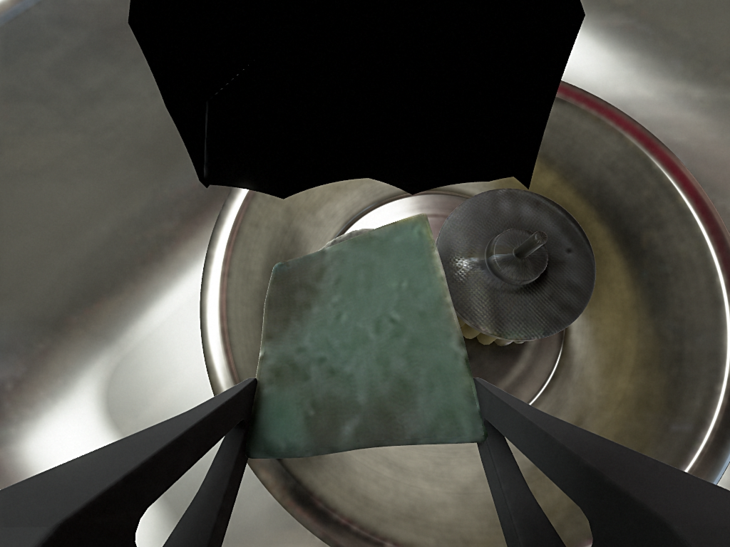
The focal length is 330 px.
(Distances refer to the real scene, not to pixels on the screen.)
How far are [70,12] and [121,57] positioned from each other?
2.4 cm

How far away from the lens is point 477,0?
0.62 inches

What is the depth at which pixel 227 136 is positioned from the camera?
0.02 m

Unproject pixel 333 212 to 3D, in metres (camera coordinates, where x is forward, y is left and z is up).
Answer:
(0.235, 0.022, 0.043)

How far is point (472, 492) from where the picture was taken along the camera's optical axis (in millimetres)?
162

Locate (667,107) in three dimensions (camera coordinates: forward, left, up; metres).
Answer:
(0.252, -0.230, 0.127)

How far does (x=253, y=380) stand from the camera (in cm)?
11.5

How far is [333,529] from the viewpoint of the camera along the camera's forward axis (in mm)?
130

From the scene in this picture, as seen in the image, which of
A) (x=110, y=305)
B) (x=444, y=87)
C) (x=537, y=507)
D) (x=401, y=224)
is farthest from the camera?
(x=110, y=305)

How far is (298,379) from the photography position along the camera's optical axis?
0.12 metres

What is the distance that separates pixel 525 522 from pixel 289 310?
4.08 inches

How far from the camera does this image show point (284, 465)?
13.8cm

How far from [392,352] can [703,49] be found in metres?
0.31

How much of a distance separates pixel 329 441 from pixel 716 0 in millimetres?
344

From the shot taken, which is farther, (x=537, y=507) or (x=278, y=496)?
(x=278, y=496)

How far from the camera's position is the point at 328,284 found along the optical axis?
14.6cm
